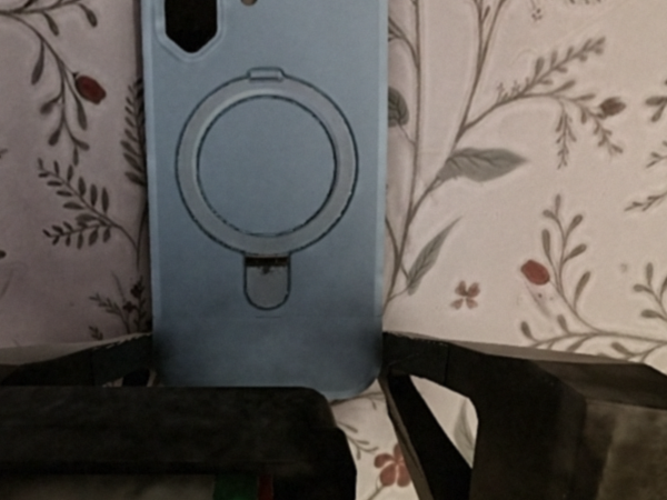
Prompt: I'm trying to tell which is farther from the camera, point (556, 87) or the light blue phone case at pixel (224, 188).
Response: point (556, 87)

Prompt: Depth estimate for point (277, 157), please.
Response: about 4.4in

Prompt: Tell me which of point (272, 466) and point (161, 305) sits nearer to the lens.
Response: point (272, 466)

Prompt: how far away is point (255, 138) from the camera in this shot
Response: about 4.4in

Prompt: How far away from the viewer does point (186, 247) sit?
Response: about 4.4in

Prompt: How far away from the viewer does point (249, 306) sit?
Response: about 4.7in

